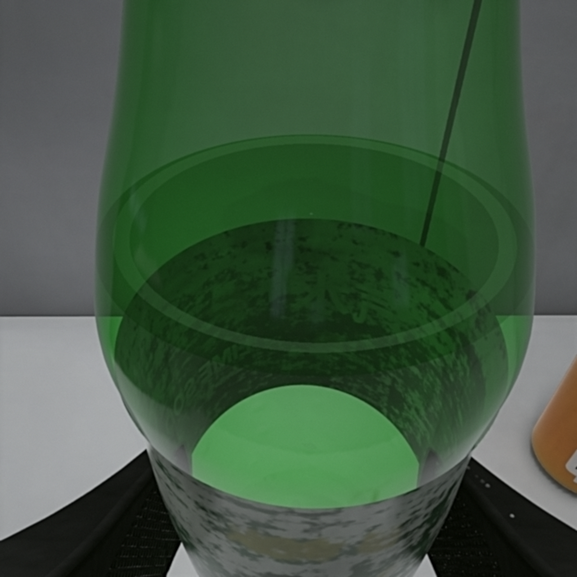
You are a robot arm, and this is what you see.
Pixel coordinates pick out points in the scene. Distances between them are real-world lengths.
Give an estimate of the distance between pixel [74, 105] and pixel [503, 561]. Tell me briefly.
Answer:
Roughly 28.5 cm.
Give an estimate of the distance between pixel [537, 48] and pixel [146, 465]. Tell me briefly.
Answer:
Roughly 27.1 cm.
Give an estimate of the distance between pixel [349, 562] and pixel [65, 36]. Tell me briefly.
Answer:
Roughly 27.3 cm.
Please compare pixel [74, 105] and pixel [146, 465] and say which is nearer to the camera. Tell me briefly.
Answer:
Pixel [146, 465] is nearer the lens.
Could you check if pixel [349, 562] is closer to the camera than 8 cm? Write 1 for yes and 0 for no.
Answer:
1
